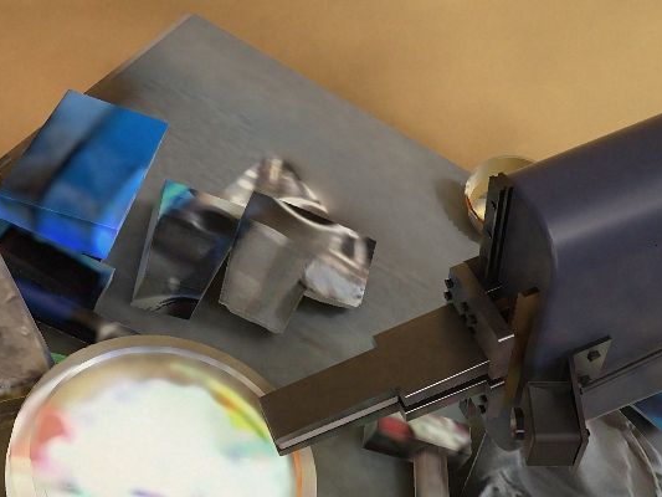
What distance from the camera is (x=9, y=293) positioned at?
34.2 cm

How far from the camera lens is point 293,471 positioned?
32.4 centimetres

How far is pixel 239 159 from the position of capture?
0.681 metres

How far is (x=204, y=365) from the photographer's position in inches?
13.52

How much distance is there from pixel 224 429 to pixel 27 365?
0.077 metres

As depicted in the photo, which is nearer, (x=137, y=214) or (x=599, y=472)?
(x=599, y=472)

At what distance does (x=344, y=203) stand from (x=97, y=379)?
16.07 inches

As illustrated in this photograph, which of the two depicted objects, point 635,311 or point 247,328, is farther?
point 247,328

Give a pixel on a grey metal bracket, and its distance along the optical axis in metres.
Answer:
(309, 254), 0.547 metres

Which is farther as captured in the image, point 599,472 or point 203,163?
point 203,163

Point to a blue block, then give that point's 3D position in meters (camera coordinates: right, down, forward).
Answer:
[66,209], at (-0.139, -0.021, 0.453)

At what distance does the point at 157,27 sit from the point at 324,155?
0.903ft

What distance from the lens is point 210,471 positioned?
31.0cm

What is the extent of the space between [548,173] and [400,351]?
0.088 metres

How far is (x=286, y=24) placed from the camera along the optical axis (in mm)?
865

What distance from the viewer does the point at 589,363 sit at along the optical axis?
328mm

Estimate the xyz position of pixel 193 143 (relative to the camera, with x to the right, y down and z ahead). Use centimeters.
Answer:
(-10.7, -8.1, 66.8)

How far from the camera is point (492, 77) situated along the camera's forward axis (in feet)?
2.776

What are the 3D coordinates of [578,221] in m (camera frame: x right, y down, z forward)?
(0.079, -0.009, 0.274)
